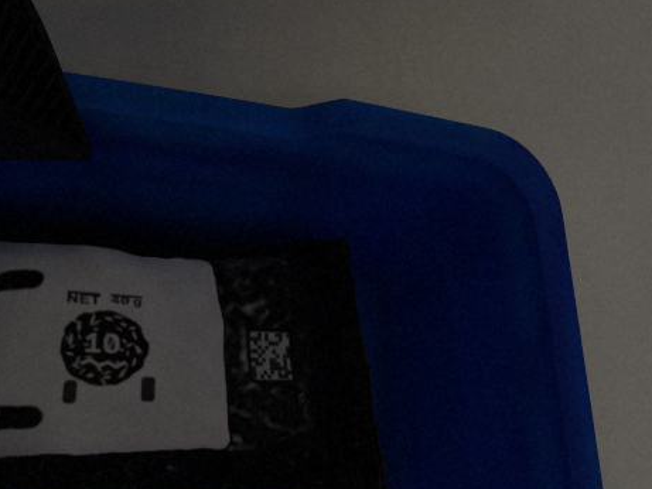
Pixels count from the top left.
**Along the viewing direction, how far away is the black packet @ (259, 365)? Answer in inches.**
10.5 inches

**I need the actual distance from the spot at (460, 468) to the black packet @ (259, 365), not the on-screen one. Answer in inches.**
2.8 inches

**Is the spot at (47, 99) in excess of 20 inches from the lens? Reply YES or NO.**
NO

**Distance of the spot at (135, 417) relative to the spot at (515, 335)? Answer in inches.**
4.4 inches

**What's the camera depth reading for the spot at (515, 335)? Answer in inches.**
10.6 inches

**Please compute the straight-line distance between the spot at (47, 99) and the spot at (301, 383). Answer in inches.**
5.1 inches

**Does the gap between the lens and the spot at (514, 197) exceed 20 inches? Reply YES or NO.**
NO

